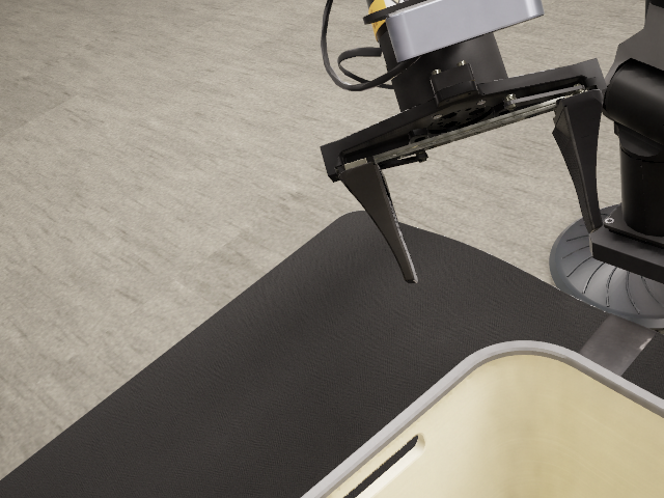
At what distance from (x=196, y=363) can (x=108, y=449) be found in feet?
0.385

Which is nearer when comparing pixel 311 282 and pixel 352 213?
pixel 311 282

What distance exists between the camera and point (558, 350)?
408 mm

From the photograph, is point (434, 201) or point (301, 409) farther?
point (434, 201)

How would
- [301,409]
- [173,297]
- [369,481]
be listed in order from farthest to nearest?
[173,297]
[301,409]
[369,481]

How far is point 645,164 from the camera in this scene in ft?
2.151

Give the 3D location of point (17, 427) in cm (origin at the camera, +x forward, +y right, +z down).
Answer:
(182.7, -75.6, 43.0)

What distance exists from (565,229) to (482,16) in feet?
5.312

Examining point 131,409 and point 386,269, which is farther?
point 386,269

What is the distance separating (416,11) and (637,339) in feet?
1.393

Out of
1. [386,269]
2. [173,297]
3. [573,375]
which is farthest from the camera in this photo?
[173,297]

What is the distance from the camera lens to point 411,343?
720mm

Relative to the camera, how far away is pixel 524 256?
1879mm

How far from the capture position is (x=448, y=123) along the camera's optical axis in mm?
456

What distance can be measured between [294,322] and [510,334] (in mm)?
219

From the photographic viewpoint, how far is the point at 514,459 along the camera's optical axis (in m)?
0.473

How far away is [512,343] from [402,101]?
0.149 meters

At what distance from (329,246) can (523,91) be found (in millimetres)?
465

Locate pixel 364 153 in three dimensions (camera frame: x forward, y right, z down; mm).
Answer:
(446, 19, -56)

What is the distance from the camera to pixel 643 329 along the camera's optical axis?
0.670m

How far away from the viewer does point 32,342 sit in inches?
81.29

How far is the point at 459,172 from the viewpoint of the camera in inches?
87.32

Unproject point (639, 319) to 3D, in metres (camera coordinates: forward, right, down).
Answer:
(1.615, 0.653, 0.149)
